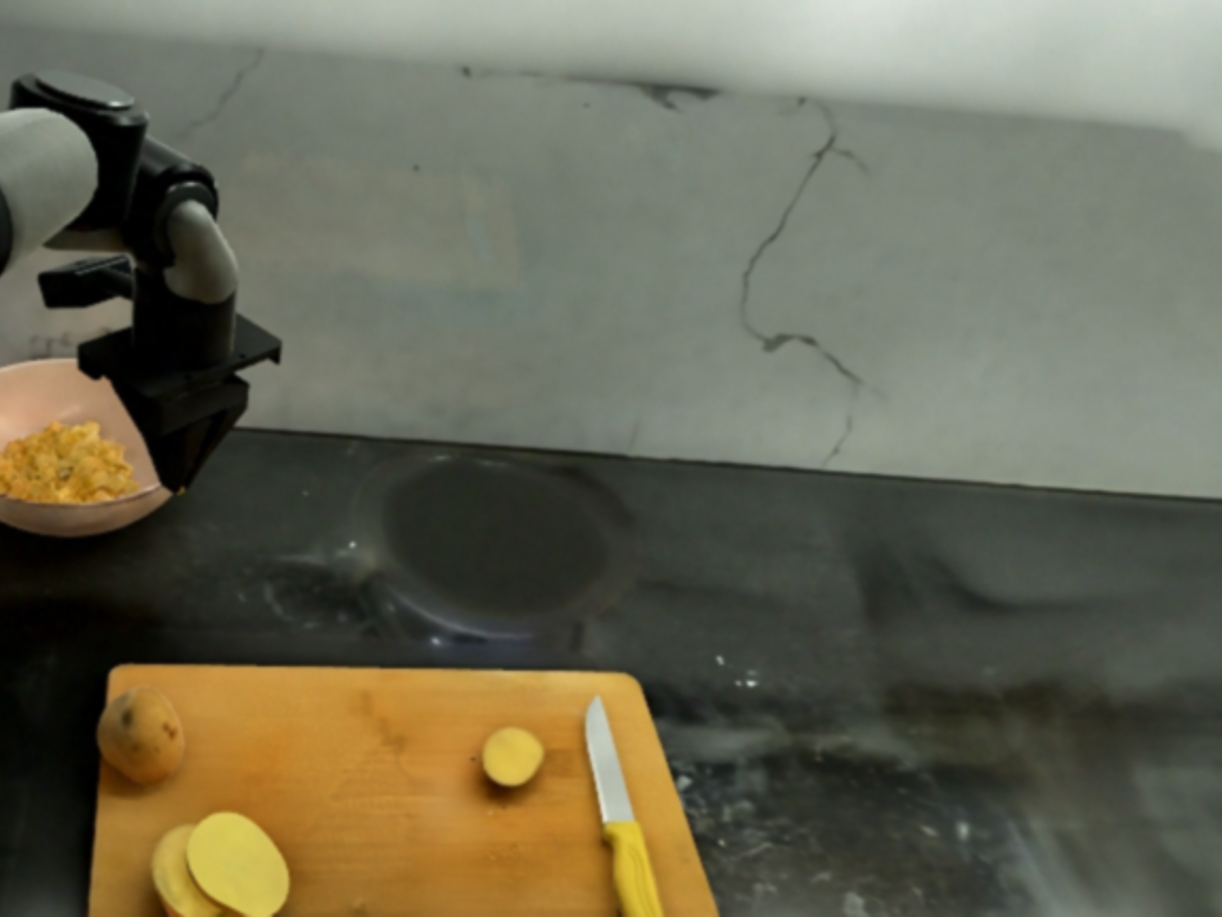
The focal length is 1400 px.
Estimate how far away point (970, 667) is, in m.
0.973
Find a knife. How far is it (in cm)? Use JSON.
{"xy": [648, 903], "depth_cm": 73.4}
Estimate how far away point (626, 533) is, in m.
1.039
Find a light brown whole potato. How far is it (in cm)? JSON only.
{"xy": [153, 737], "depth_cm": 74.9}
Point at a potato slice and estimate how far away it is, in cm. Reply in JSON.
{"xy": [177, 841], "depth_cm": 70.9}
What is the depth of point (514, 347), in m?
1.051
